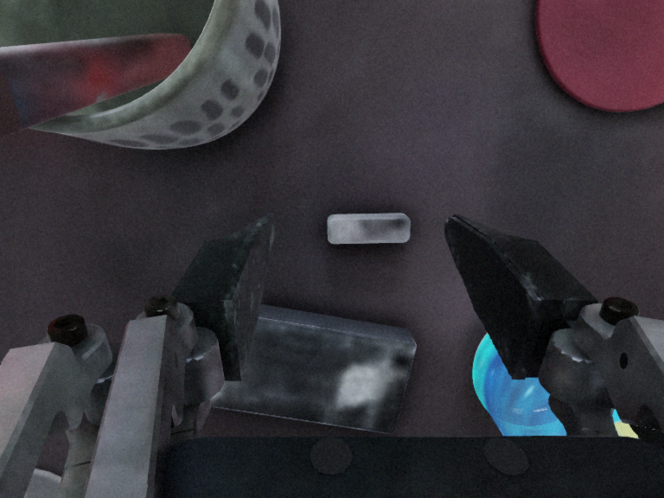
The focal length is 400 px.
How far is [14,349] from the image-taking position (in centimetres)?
5.1

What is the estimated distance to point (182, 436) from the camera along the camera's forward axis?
0.067m

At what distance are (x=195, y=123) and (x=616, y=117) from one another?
0.194 meters

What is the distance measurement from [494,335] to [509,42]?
0.154 metres

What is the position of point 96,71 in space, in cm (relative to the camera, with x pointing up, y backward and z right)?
(4.7, -10.6, -6.2)

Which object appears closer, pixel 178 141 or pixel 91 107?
pixel 178 141

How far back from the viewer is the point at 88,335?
6.5 centimetres

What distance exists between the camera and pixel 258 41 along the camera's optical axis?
0.425 ft

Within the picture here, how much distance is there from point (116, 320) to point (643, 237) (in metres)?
0.279

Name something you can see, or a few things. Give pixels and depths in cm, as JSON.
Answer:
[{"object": "grey eraser", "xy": [347, 229], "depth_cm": 19.1}]

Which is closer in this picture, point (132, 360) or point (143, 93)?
point (132, 360)

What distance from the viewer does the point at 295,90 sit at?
0.621 ft

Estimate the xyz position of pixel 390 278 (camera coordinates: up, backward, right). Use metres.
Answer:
(-0.016, -0.210, 0.031)

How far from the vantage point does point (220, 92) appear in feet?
0.411

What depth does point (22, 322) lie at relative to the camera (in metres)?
0.212

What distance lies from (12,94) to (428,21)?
0.167m

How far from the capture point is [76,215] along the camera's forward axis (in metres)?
0.200

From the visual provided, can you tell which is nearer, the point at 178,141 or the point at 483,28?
the point at 178,141
